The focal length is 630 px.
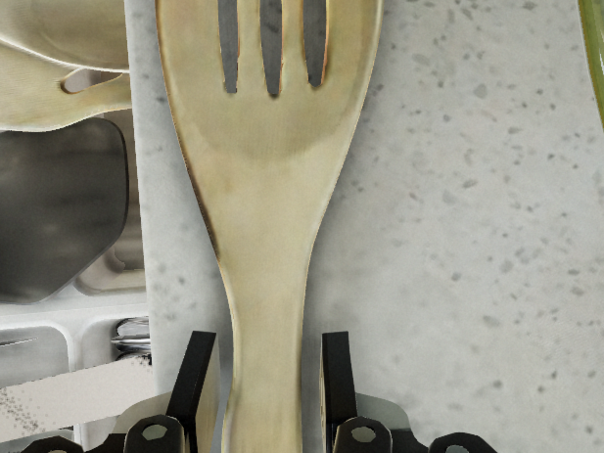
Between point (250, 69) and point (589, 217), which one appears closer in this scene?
point (250, 69)

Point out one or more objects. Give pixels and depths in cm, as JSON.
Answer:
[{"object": "slotted wooden spoon", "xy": [254, 178], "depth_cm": 16.6}]

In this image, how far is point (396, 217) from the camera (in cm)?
19.0

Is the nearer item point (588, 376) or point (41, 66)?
point (588, 376)

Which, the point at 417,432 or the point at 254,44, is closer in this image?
the point at 254,44

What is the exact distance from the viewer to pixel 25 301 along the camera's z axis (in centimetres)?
27.8

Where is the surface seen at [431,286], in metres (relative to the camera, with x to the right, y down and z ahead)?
(0.039, 0.018, 0.191)

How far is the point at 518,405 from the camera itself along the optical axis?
19.4 cm

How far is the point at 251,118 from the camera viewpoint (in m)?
0.167

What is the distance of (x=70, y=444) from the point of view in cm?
12.8

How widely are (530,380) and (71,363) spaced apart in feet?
0.648

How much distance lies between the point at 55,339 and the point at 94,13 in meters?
0.167

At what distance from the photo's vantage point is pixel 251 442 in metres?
0.169

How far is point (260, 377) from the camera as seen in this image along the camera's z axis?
169mm

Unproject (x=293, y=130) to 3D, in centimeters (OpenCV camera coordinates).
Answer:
(-0.2, -2.6, 16.8)

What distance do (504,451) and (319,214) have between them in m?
0.096

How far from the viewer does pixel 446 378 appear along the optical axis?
19.1 centimetres

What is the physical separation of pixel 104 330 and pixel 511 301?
20.8cm
